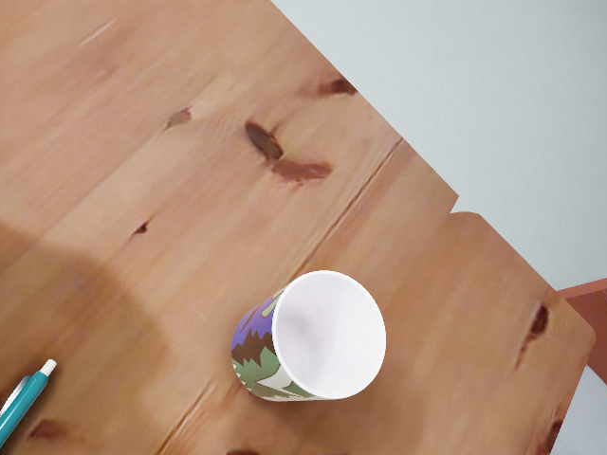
From this vantage point, how far off is the patterned cup at x=299, y=357? In cm, please. Leave out the unit.
Answer:
51.0
From this vantage point, how far off is the spot at x=132, y=26? In cm, please. Leave out the unit.
Answer:
53.5
From this vantage point, how far off is the spot at x=363, y=101? In cm, please. Leave out the unit.
Answer:
62.2
From this vantage point, how far off is the spot at x=365, y=285? In cm, please. Leave out the unit.
Answer:
56.4
From this vantage point, how far off is the spot at x=558, y=221? In cm, please. Leave out the unit.
Answer:
178.4
From this vantage point, how far off is the spot at x=316, y=199? In cm, please. Leave out the unit.
Answer:
56.7
